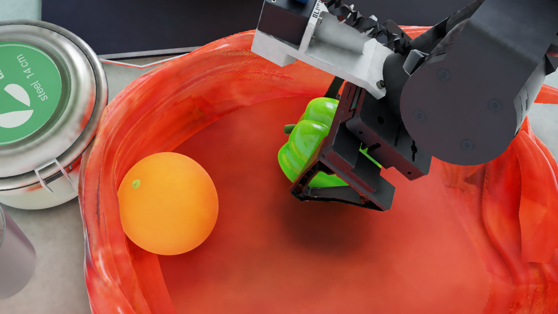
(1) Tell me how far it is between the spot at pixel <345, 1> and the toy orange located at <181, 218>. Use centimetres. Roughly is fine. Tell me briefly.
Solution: Around 27 centimeters.
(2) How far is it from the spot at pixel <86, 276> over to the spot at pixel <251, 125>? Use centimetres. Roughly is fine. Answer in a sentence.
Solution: The distance is about 19 centimeters.
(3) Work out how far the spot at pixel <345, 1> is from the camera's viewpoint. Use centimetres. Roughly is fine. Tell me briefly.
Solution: Depth: 60 centimeters.
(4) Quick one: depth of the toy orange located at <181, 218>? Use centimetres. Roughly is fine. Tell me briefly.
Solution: 45 centimeters.
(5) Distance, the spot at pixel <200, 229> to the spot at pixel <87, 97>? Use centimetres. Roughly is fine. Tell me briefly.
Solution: Just about 12 centimeters.
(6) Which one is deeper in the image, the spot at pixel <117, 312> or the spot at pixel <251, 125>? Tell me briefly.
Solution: Probably the spot at pixel <251, 125>.
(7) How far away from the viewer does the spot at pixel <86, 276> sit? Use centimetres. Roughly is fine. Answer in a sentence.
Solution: I'd estimate 44 centimeters.
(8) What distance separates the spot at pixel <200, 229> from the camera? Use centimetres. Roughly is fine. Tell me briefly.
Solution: Approximately 46 centimeters.
